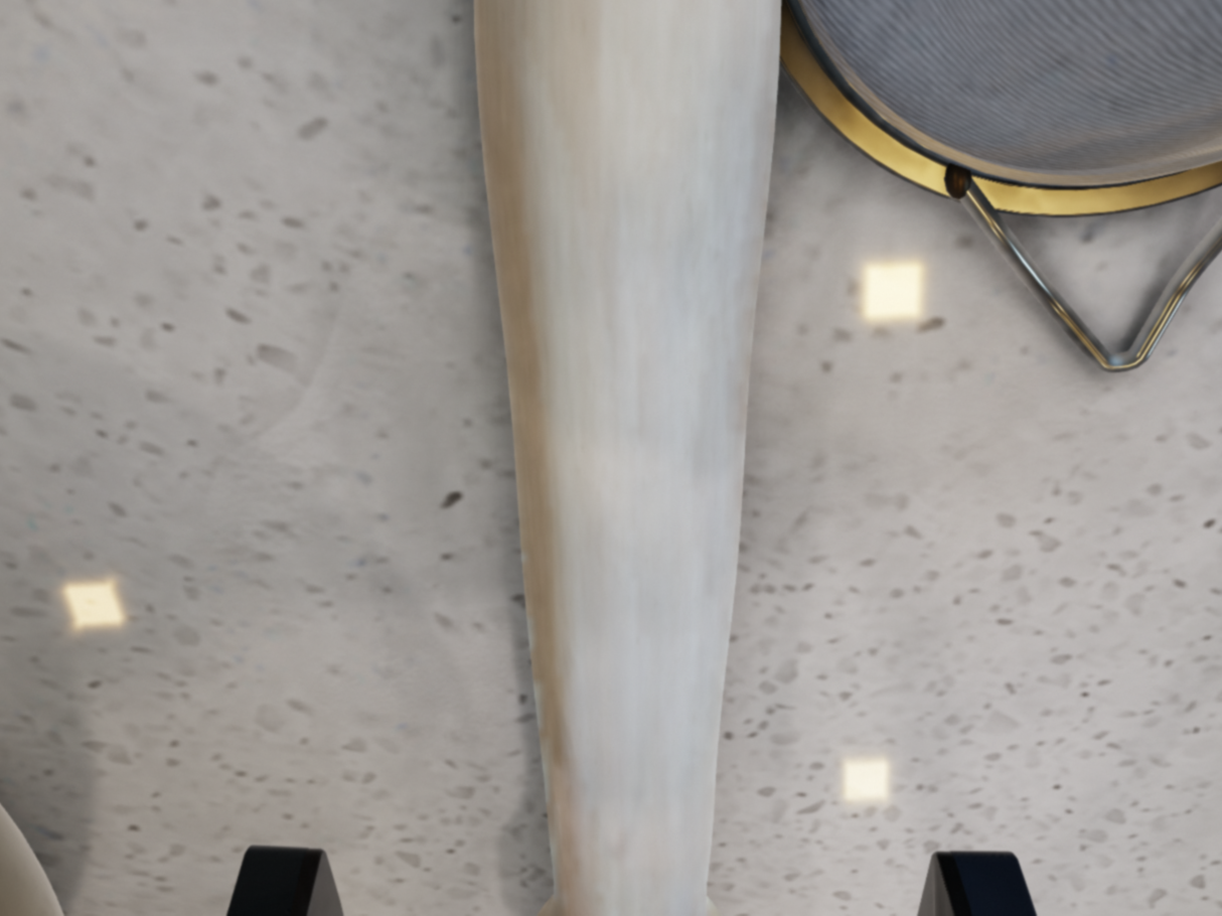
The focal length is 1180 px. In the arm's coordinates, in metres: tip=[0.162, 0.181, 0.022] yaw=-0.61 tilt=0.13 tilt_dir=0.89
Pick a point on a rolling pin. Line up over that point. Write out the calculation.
Rolling pin: at (574, 94)
Where the gripper would land: (631, 575)
Error right in the image ≈ -0.006 m
Error up in the image ≈ 0.064 m
Image right, in the arm's axes = (cos(yaw), sin(yaw)) = (cos(-0.61), sin(-0.61)) = (0.820, -0.573)
Image up, in the arm's axes = (-sin(yaw), cos(yaw)) = (0.573, 0.820)
Move = error right · image right + error up · image up = -0.006 · (0.820, -0.573) + 0.064 · (0.573, 0.820) = (0.032, 0.056) m
Target = tip + move = (0.162, 0.181) + (0.032, 0.056) = (0.194, 0.237) m
Length of the move = √(0.032² + 0.056²) = 0.064 m
Lined up before moving (within 0.02 m)? 0.064 ≥ 0.02, so no
